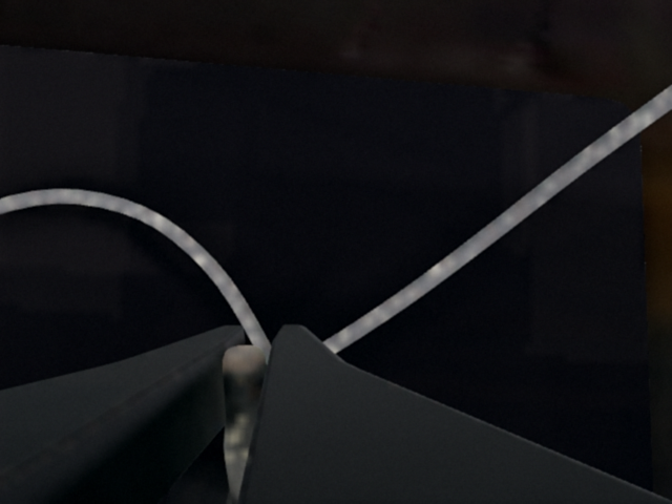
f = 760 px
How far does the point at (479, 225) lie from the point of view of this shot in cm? 19.6 cm
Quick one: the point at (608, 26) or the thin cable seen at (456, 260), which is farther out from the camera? the point at (608, 26)
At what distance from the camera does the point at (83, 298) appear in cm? 18.8 cm
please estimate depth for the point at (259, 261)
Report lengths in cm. 19.2 cm
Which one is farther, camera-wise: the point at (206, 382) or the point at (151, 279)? the point at (151, 279)
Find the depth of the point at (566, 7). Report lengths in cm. 21.9 cm
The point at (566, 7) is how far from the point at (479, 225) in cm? 7.4 cm
